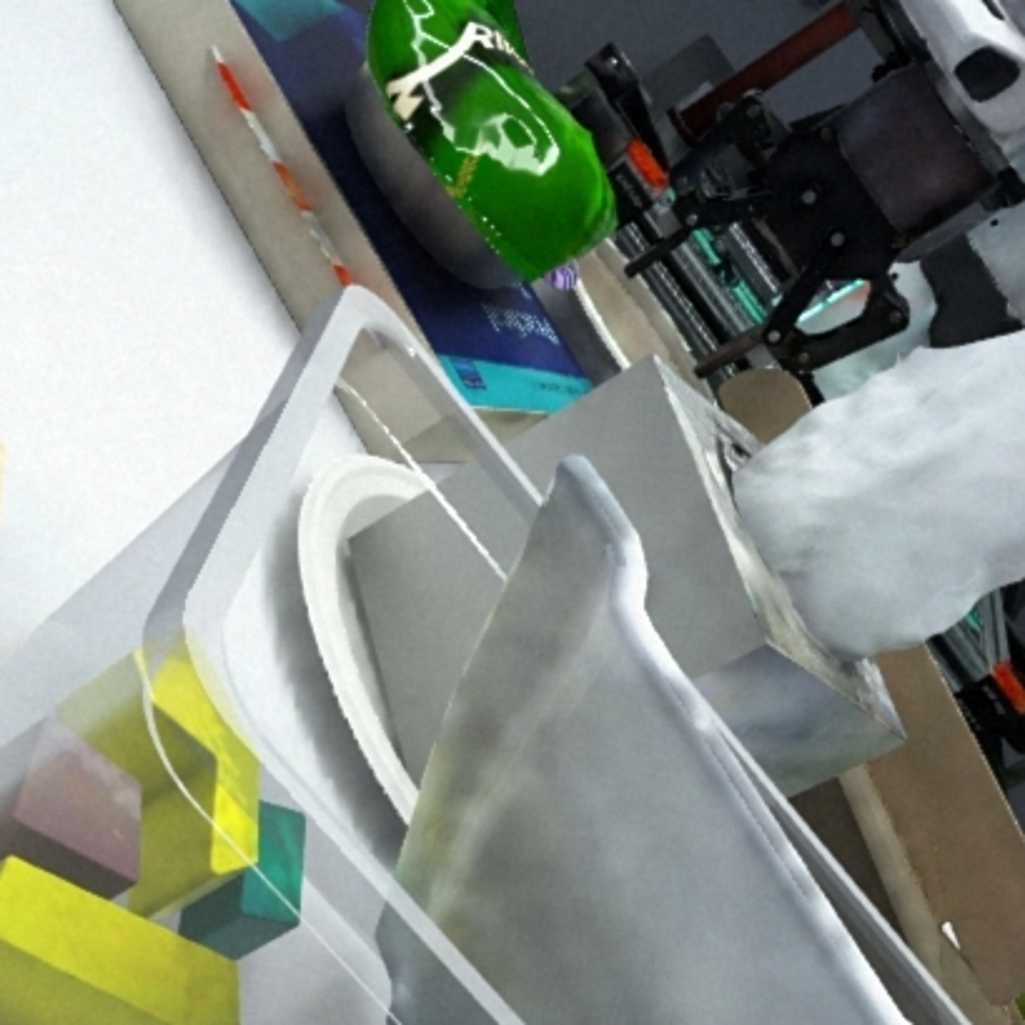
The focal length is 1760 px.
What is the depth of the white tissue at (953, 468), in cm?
55.1
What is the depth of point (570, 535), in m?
0.291
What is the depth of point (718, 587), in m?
0.531
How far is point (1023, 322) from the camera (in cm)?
124.1
